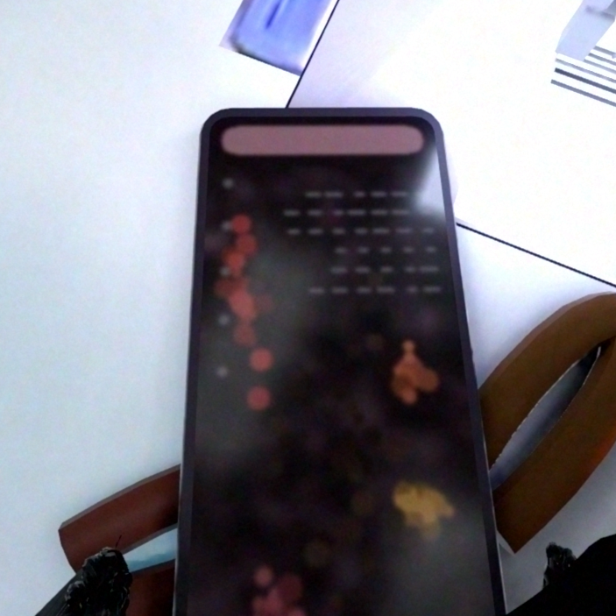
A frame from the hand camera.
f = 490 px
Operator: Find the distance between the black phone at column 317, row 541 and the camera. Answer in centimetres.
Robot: It's roughly 11.3 centimetres from the lens.
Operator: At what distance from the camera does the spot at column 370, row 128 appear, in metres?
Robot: Around 0.151 metres.
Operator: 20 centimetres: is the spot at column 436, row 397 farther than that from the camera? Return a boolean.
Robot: false
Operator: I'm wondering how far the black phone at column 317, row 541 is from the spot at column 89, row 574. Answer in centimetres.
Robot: 4.9 centimetres or so.
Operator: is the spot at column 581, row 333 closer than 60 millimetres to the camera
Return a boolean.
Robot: false
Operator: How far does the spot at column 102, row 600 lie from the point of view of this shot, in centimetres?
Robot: That's 9.5 centimetres.
